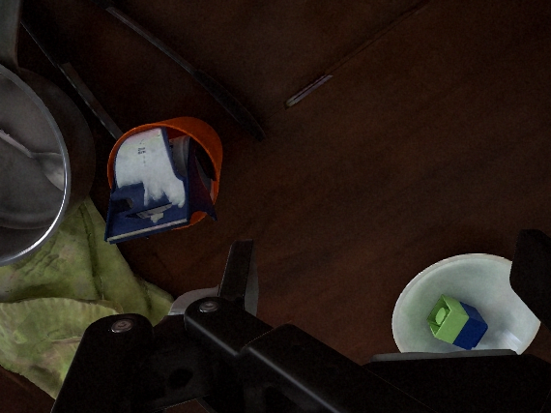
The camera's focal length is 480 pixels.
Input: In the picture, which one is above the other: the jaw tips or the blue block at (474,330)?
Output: the jaw tips
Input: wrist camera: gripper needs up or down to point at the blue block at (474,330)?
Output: down
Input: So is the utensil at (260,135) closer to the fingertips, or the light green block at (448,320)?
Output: the utensil
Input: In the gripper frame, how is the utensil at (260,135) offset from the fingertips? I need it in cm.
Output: 5.2cm to the left / 1.6cm down / 23.2cm forward
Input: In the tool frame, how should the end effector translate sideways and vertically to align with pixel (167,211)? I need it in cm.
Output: 10.6cm to the left / 3.7cm down
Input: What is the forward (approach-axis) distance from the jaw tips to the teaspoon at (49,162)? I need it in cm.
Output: 24.7cm
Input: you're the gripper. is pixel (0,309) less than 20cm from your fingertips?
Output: no
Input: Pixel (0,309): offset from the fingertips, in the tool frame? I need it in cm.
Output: 27.7cm to the left / 15.5cm down / 20.4cm forward
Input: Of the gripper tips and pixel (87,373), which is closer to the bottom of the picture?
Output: pixel (87,373)
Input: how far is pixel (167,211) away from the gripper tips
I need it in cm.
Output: 16.9cm
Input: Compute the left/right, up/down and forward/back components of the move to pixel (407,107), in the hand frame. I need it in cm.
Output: 6.9cm to the right / 0.2cm up / 24.9cm forward
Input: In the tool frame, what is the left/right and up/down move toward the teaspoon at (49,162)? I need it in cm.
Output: 22.9cm to the left / 3.9cm down
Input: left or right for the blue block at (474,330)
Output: right
